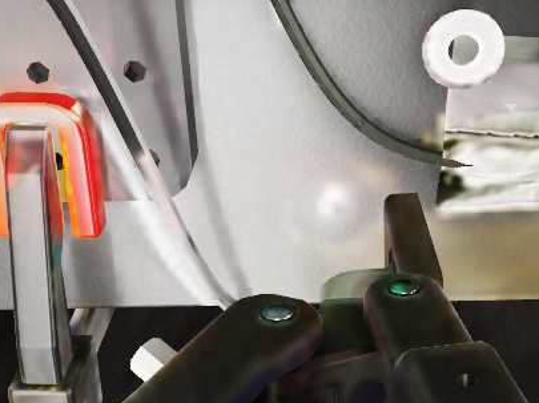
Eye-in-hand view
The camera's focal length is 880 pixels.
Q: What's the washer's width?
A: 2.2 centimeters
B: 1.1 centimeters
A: A: 2.2 centimeters
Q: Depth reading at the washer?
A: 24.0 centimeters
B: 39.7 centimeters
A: A: 24.0 centimeters
